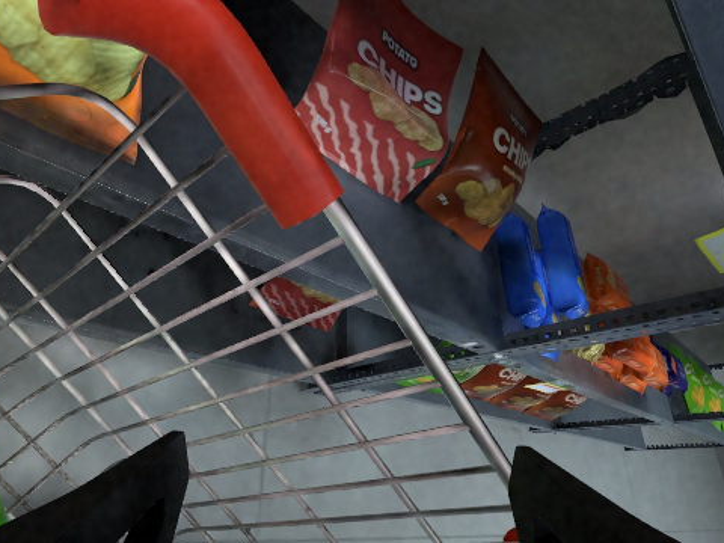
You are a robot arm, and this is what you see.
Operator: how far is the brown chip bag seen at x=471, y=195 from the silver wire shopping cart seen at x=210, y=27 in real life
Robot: Approximately 58.4 centimetres
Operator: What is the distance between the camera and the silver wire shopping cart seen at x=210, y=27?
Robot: Approximately 13.0 centimetres
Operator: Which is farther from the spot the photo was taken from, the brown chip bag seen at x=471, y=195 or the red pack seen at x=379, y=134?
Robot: The brown chip bag
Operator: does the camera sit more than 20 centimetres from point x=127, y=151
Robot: Yes
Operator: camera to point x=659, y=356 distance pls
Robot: Approximately 123.5 centimetres
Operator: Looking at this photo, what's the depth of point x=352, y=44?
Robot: Approximately 51.8 centimetres
